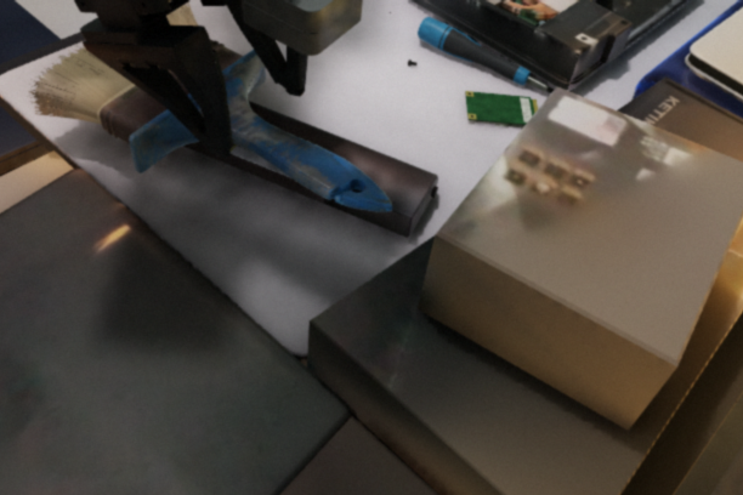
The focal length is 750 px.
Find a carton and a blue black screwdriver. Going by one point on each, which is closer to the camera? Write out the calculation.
Carton: at (566, 200), depth: about 33.7 cm
Blue black screwdriver: at (442, 33), depth: about 54.7 cm
Depths: 33.7 < 54.7
Closer to the camera: carton
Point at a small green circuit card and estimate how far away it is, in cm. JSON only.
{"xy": [482, 112], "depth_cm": 51.6}
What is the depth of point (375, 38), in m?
0.559
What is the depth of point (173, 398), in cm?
35.2
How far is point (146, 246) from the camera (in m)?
0.405
